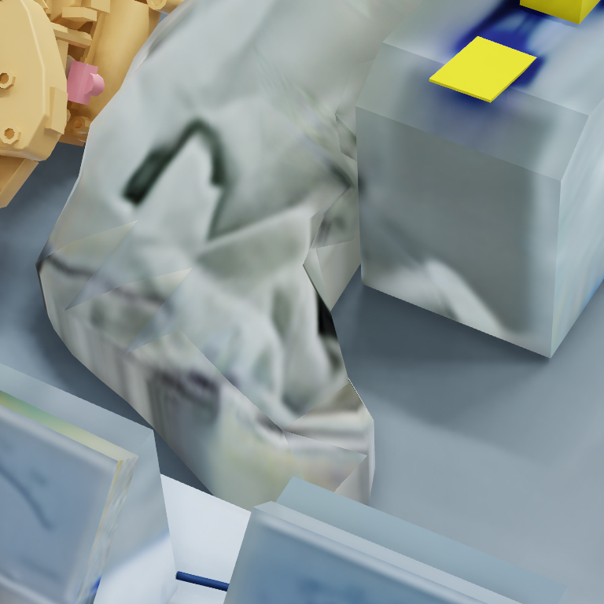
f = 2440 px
**Question:** Along the viewing direction, how far away is point <105, 515> in m?
**Answer:** Approx. 0.518 m.

**Question:** Which is nearer to us in this shot, point <326, 344> or point <343, 591>?
**Answer:** Point <343, 591>.

**Question:** i need the depth for point <314, 195>
Answer in m.
**Answer:** Approx. 0.689 m.

**Question:** How much distance lies between point <314, 195> and point <343, 591>, point to point in m?
**Answer:** Approx. 0.211 m.

**Question:** depth of point <506, 220>
Answer in m.
**Answer:** Approx. 0.667 m.

**Question:** If I'm looking through this camera, how far away is point <523, 75> in m?
**Answer:** Approx. 0.656 m.

